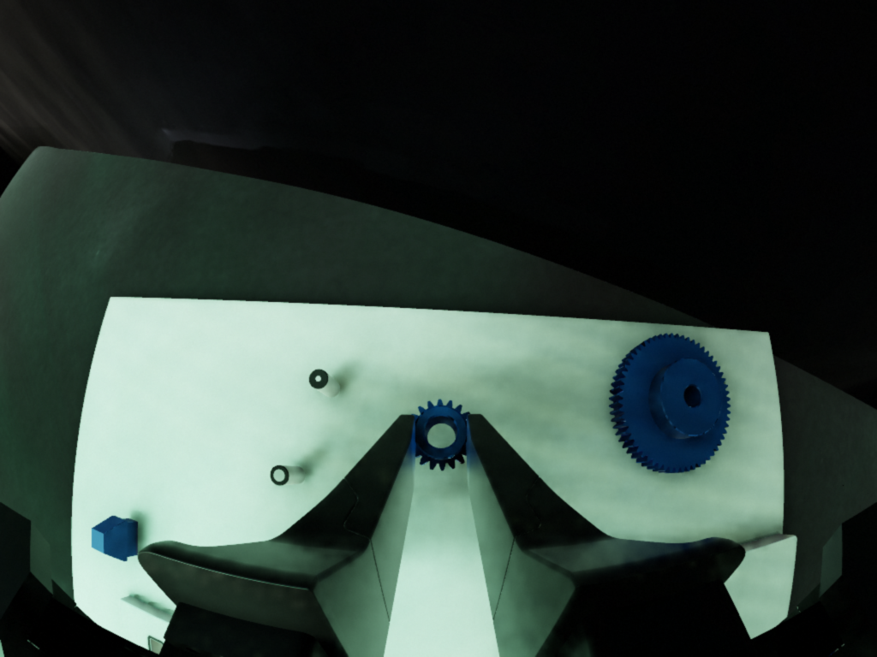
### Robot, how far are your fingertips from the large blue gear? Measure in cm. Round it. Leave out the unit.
10

